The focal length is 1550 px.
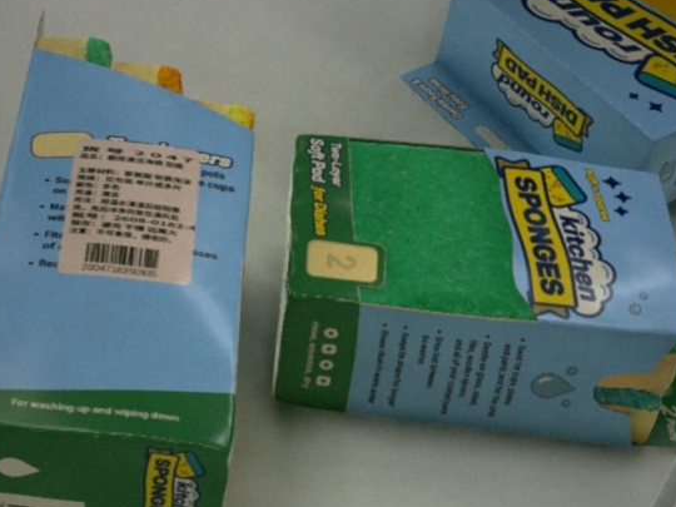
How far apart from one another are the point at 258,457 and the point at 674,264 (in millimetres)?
134

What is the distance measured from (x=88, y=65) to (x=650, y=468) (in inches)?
8.07

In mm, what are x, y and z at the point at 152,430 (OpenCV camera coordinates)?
(-43, 41, 360)

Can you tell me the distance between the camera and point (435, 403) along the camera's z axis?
0.46 m

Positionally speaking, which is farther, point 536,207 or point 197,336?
point 536,207

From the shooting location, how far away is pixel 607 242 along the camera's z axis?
0.46 m

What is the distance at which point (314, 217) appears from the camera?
454mm

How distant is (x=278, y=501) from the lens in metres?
0.44

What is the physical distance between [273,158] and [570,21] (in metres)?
0.12

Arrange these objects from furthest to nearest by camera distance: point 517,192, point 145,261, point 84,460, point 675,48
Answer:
point 675,48 > point 517,192 > point 145,261 > point 84,460

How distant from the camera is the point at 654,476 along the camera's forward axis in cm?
46.5

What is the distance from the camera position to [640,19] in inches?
22.12

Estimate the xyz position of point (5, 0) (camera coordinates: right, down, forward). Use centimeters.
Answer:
(-12.3, -9.4, 57.5)

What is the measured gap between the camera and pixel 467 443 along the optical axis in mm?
462

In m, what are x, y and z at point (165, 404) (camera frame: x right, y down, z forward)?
(-0.041, 0.036, 0.366)

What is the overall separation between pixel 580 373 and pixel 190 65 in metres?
0.20

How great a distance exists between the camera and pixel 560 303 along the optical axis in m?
0.44

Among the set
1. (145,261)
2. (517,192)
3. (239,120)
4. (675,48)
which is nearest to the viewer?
(145,261)

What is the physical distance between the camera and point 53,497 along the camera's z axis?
1.226ft

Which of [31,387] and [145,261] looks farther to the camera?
[145,261]

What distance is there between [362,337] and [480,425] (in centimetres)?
5.1

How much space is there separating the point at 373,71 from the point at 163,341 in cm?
22.6

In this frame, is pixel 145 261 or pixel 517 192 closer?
pixel 145 261
